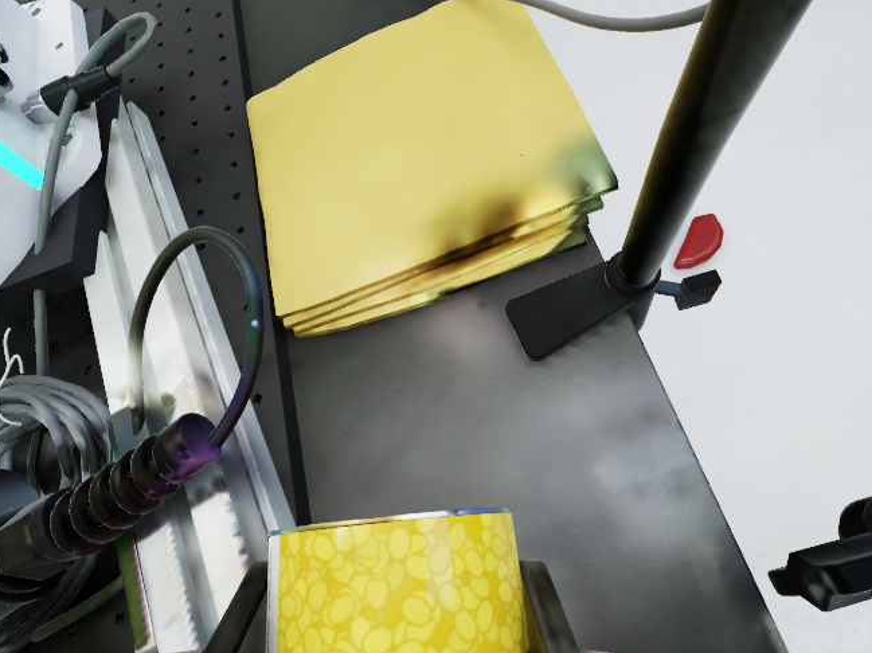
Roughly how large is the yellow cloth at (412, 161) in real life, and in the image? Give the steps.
Actual size ≈ 16.9 cm
Edge pixels: (264, 217), (577, 100)
Size in pixels = √((577 − 264)² + (217 − 100)²) = 334 px
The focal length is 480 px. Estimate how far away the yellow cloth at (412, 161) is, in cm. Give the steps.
Depth = focal length × actual size ÷ size in pixels = 480 × 16.9 ÷ 334 = 24.3 cm
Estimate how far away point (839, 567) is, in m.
0.108
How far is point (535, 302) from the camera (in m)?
0.207
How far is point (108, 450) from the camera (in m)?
0.227
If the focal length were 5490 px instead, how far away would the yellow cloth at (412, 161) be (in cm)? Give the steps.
Depth = focal length × actual size ÷ size in pixels = 5490 × 16.9 ÷ 334 = 277.8 cm
